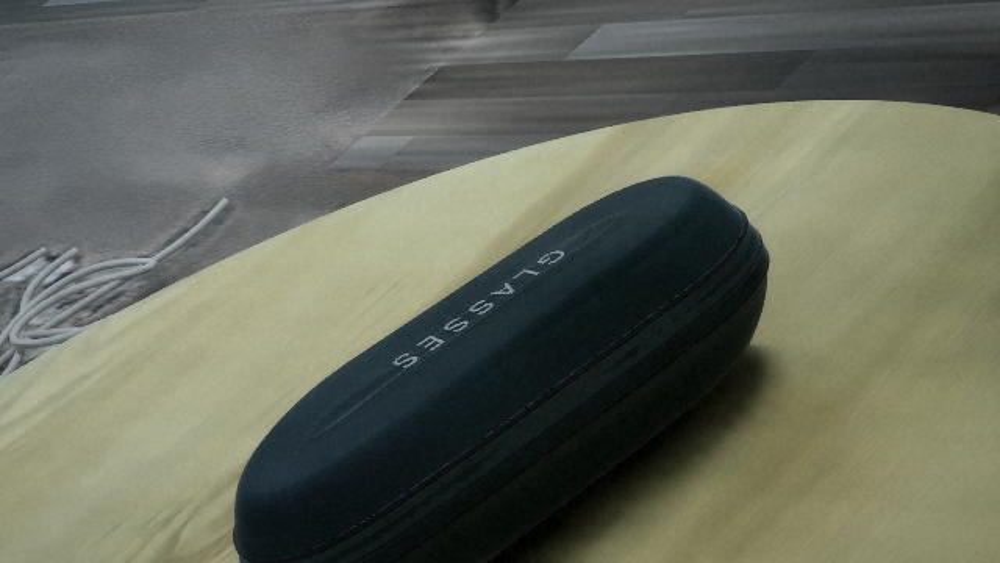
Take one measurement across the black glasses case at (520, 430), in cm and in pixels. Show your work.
Real size ≈ 6.7 cm
Edge pixels: (436, 302), (568, 501)
Size in the image = √((568 - 436)² + (501 - 302)²) = 239 px
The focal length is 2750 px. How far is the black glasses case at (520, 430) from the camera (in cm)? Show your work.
Depth = focal length · real size / size in the image = 2750 · 6.7 / 239 = 77.1 cm
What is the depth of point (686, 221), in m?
0.74
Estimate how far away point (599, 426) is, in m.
0.73
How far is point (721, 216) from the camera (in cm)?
74.5
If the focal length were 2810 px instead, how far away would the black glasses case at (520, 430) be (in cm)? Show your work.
Depth = focal length · real size / size in the image = 2810 · 6.7 / 239 = 78.8 cm
